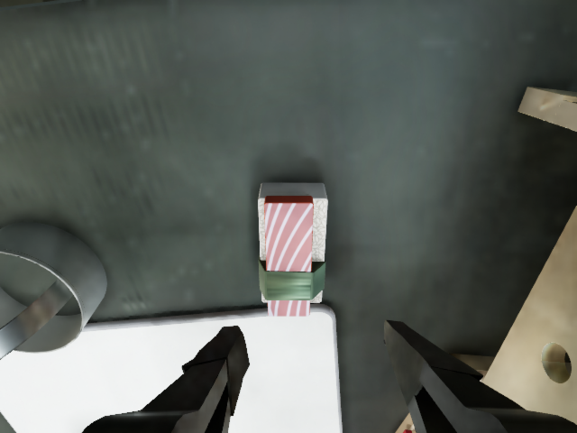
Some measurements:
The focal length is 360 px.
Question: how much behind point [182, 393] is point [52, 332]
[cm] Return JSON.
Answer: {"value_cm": 13.7}

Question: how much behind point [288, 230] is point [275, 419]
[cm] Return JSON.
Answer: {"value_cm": 11.3}

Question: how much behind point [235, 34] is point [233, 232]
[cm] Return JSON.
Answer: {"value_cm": 5.2}

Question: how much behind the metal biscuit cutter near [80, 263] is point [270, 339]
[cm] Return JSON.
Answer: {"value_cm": 3.9}

